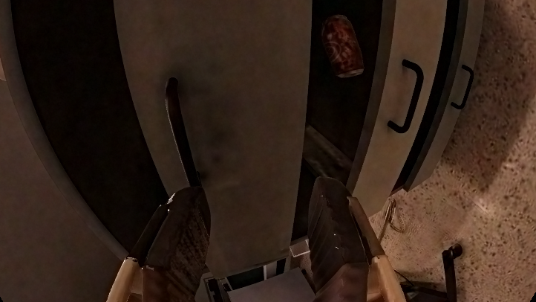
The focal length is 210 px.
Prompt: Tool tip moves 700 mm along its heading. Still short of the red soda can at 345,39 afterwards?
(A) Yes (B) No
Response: B

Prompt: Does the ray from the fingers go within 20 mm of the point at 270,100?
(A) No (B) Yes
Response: B

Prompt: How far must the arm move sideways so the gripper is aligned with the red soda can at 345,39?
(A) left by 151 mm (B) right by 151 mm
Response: B

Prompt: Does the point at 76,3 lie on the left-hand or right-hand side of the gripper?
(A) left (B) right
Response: A

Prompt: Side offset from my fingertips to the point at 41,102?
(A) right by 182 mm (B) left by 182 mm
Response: B

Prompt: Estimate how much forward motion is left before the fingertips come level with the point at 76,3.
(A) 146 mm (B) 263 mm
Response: A

